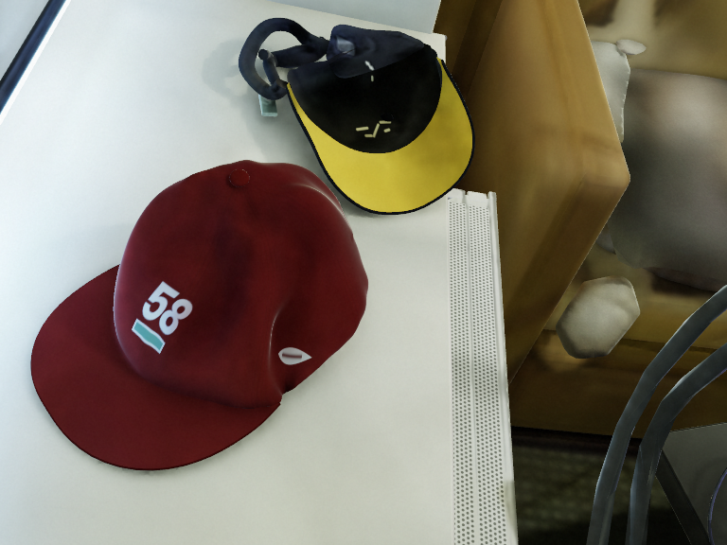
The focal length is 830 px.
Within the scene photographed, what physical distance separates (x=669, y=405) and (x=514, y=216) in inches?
43.55

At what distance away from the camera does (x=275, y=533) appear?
0.578 m

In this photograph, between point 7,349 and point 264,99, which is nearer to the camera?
point 7,349

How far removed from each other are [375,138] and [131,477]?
446mm

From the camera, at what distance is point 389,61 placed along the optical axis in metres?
0.865

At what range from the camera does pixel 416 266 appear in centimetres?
76.9

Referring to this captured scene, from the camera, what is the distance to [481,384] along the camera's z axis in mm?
903

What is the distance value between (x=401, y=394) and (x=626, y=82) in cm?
97.9

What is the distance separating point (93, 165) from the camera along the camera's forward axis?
2.553ft

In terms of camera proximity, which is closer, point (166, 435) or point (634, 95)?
point (166, 435)

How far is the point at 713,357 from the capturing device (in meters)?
0.224

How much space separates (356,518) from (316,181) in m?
0.265

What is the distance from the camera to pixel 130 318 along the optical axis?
61.5cm

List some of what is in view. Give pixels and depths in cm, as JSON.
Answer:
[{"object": "maroon cap", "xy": [194, 306], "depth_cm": 60.3}]

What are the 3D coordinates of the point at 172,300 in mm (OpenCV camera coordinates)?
(-139, 20, 602)

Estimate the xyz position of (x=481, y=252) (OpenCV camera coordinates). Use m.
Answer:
(0.147, -0.025, 1.035)

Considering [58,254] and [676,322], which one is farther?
[676,322]

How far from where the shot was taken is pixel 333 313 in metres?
0.648
